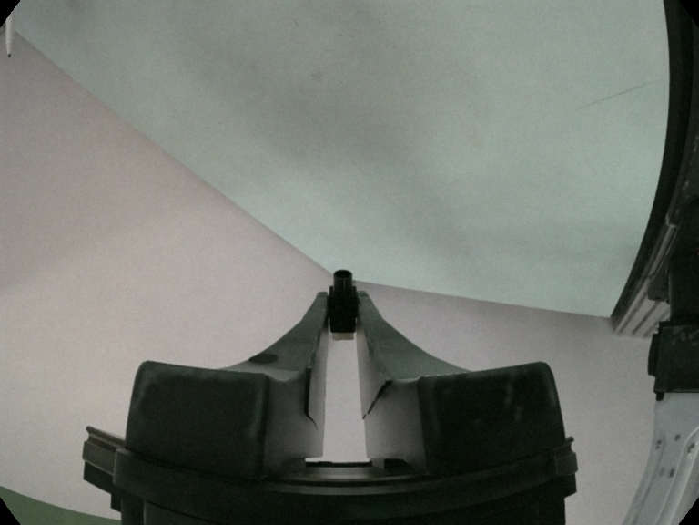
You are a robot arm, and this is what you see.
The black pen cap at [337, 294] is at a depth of 13.8 centimeters.
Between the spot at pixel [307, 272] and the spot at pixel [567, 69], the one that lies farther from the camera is the spot at pixel [307, 272].
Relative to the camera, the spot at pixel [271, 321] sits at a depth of 72.9 centimeters.
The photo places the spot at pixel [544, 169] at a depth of 20.6 centimeters.
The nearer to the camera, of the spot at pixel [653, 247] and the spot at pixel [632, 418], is the spot at pixel [653, 247].
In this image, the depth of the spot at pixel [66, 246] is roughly 36.4 centimeters.
